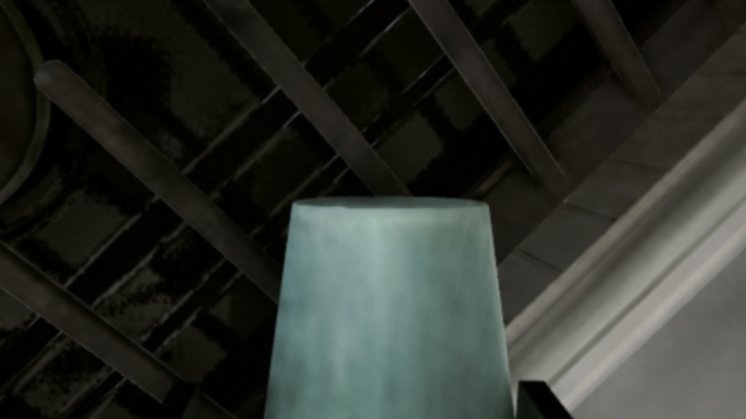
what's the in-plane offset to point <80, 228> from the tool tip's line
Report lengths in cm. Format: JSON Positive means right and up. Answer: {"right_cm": -11.5, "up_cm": 3.2}
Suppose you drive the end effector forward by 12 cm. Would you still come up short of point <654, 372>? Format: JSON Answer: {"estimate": false}
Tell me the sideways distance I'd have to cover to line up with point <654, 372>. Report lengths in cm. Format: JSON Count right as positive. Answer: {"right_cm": 13.1}
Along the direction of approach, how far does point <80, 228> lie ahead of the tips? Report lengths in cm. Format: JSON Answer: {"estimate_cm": 6.5}
